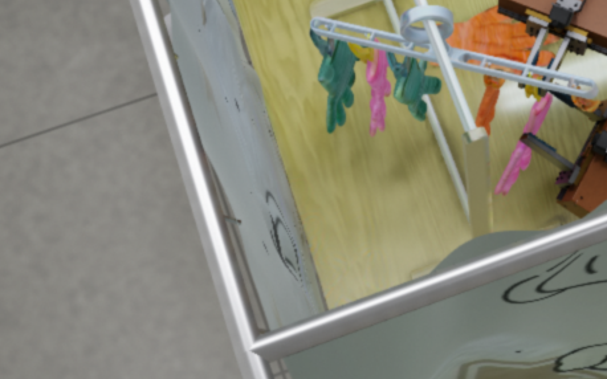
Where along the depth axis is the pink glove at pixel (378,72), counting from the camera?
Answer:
199 cm
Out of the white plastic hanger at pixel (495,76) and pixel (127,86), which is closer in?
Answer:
the white plastic hanger at pixel (495,76)
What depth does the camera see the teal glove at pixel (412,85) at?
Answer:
196 cm
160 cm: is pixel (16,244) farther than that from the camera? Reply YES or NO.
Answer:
YES
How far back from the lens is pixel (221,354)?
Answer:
291 cm
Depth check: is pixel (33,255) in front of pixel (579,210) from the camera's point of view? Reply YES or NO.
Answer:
NO
